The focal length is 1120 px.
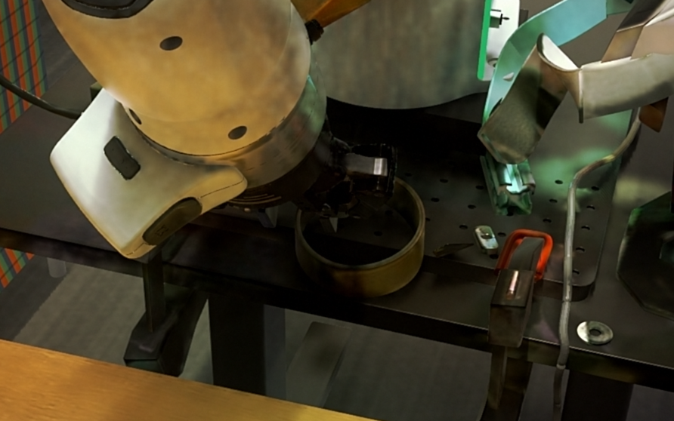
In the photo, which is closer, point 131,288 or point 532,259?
point 532,259

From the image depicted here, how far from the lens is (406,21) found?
2.452 feet

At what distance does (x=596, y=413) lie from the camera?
123.2 centimetres

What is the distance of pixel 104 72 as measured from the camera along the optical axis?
0.415 m

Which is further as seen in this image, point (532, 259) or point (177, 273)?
point (177, 273)

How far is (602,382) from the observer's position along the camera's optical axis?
120.7 centimetres

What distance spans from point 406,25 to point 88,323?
1.352m

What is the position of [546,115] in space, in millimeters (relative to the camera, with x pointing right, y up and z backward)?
(136, 61, -725)

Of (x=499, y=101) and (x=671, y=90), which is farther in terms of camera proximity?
(x=499, y=101)

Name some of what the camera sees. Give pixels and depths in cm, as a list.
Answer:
- steel washer [607, 331]: 66.9 cm
- slide nut [485, 241]: 71.5 cm
- clamp [508, 327]: 63.1 cm

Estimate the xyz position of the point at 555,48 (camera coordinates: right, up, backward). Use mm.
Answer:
(133, 98, -680)

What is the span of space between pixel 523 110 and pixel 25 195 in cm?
34.8

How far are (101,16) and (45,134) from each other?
0.496 meters

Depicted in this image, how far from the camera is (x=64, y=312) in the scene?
6.540ft

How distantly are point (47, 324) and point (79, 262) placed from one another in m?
1.272

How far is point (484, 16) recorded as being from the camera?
0.767 metres

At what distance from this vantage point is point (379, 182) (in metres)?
0.604

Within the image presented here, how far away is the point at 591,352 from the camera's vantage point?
0.658m
